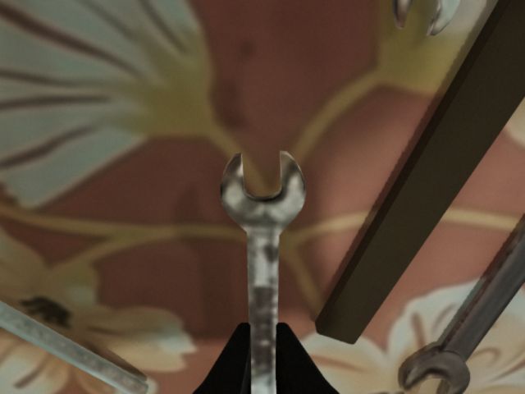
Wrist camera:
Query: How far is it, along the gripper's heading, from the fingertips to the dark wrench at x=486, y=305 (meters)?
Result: About 0.009 metres, forward only.
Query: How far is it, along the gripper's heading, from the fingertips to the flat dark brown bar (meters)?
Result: About 0.006 metres, forward only.
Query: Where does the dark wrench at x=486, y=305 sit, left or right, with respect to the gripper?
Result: It's right for the dark wrench at x=486, y=305.
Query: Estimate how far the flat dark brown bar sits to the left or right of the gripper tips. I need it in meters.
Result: Close to 0.041 metres to the right.
